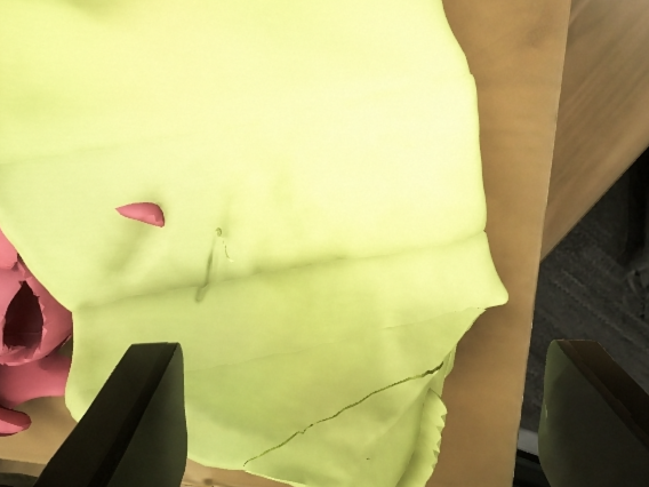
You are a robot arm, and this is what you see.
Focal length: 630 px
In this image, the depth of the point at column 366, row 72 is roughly nineteen centimetres.
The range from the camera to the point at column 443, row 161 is twenty centimetres.
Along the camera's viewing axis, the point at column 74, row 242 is twenty-one centimetres out.
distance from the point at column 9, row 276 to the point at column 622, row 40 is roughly forty-four centimetres
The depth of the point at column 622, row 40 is forty-seven centimetres.
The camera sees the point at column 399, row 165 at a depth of twenty centimetres.
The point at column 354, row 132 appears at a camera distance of twenty centimetres.
